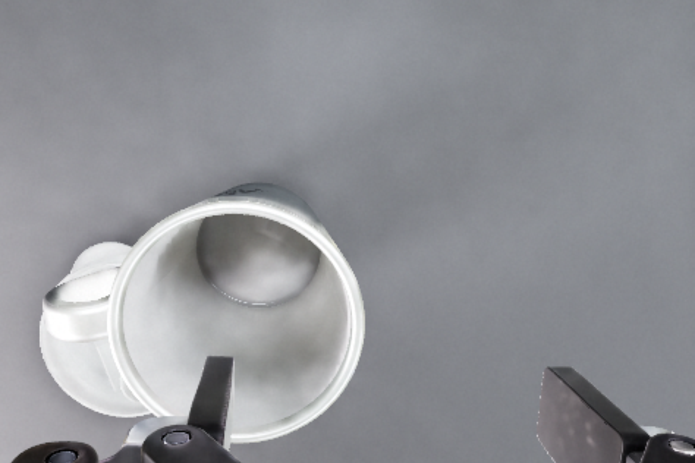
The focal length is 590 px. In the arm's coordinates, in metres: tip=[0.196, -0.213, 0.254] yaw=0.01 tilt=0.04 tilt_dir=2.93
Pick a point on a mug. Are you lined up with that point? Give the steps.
Mug: at (247, 270)
Going straight down, the gripper lands at: (341, 251)
Gap right in the picture ~ -0.049 m
Gap up in the picture ~ -0.011 m
Picture right, in the arm's axes = (cos(yaw), sin(yaw)) = (cos(0.01), sin(0.01)) = (1.000, 0.010)
Picture up, in the arm's axes = (-sin(yaw), cos(yaw)) = (-0.010, 1.000)
Move = gap right * picture right + gap up * picture up = -0.049 * (1.000, 0.010) + (-0.011) * (-0.010, 1.000) = (-0.049, -0.011) m
Goal = tip + move = (0.196, -0.213) + (-0.049, -0.011) = (0.147, -0.224) m
Distance to move = sqrt((-0.049)**2 + (-0.011)**2) = 0.050 m
Lined up (within 0.02 m)? 0.050 >= 0.02, so no
